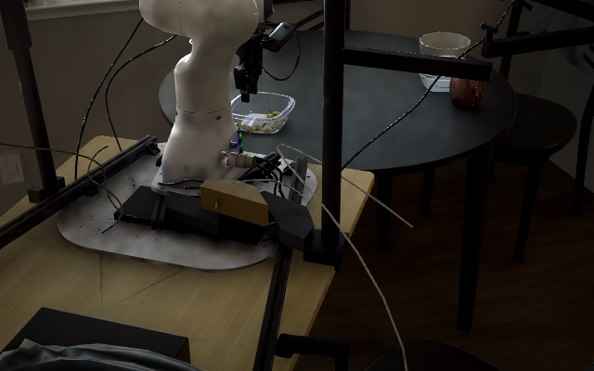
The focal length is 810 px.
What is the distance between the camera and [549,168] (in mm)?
3535

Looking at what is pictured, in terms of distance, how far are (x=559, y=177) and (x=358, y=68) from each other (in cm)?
133.8

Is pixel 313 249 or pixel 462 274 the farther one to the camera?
pixel 462 274

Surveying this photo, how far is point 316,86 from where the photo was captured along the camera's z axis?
2.428 m

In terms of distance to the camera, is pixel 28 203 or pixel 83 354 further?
pixel 28 203

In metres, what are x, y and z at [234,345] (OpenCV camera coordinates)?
(-0.099, 0.252, 1.266)

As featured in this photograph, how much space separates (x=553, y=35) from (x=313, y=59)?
144.1 cm

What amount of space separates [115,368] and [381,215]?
193.6 centimetres

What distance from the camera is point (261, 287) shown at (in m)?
1.398

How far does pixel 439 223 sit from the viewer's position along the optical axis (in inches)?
123.55

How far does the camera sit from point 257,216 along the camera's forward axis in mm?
1466

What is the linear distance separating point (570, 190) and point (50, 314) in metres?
2.625

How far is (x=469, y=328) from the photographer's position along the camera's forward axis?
8.439 ft

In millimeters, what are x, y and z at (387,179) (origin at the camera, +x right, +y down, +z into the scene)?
(320, -21, 2851)

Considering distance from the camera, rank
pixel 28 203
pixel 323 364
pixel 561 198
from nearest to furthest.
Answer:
pixel 28 203 < pixel 323 364 < pixel 561 198

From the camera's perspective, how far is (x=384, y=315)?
2.650 metres

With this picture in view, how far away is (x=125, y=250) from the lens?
4.856 feet
